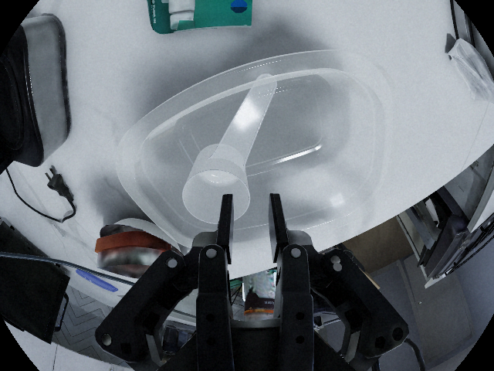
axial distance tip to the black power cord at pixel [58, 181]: 42 mm
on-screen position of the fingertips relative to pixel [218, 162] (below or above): Below
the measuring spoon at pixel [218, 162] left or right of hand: Left
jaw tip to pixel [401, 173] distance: 186 mm
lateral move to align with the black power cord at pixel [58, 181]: Left: 248 mm
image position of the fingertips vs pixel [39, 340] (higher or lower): Higher
